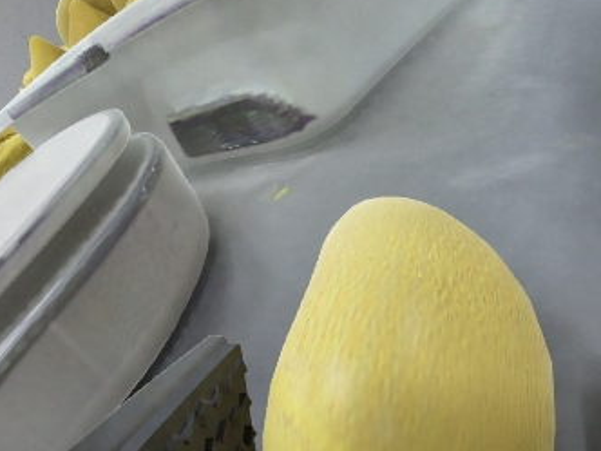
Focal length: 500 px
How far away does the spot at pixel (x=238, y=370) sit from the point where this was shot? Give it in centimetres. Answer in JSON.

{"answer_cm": 6.7}

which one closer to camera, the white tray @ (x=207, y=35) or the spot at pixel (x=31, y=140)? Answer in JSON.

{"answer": "white tray @ (x=207, y=35)"}

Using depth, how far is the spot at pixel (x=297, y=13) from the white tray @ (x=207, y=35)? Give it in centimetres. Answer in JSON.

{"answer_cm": 3.3}

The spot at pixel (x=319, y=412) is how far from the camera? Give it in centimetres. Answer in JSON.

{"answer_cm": 4.4}

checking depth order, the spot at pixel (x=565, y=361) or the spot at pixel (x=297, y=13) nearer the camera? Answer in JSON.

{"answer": "spot at pixel (x=565, y=361)"}

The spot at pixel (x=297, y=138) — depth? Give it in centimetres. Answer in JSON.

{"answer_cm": 20.7}

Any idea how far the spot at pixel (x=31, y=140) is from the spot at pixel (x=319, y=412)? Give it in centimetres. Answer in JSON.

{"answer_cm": 31.6}

